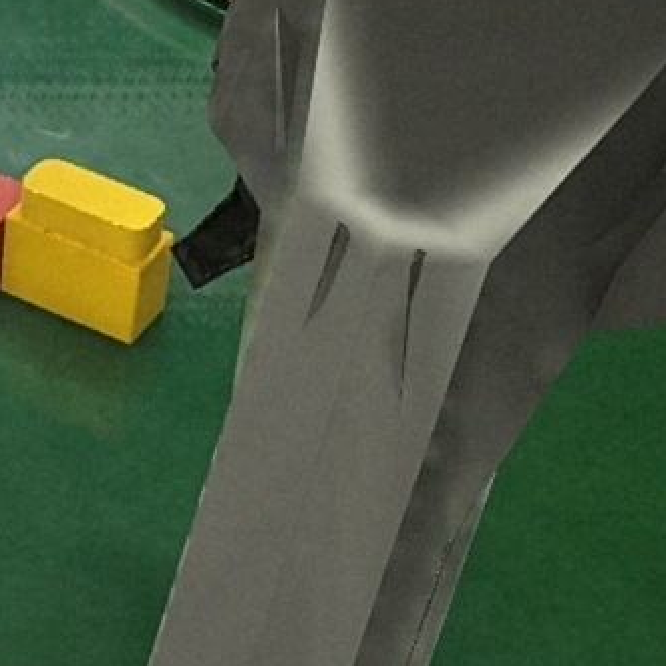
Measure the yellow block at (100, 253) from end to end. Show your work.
Real size ≈ 7.1 cm
Opposite edges: (8, 214), (166, 281)
Apparent size = √((166 - 8)² + (281 - 214)²) = 172 px
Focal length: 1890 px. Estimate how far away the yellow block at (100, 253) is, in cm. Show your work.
Depth = focal length · real size / apparent size = 1890 · 7.1 / 172 = 78.0 cm
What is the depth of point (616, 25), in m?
0.276
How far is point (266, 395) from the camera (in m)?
0.281
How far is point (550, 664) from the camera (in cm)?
68.1
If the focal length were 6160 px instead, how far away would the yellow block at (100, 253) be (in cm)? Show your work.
Depth = focal length · real size / apparent size = 6160 · 7.1 / 172 = 254.3 cm
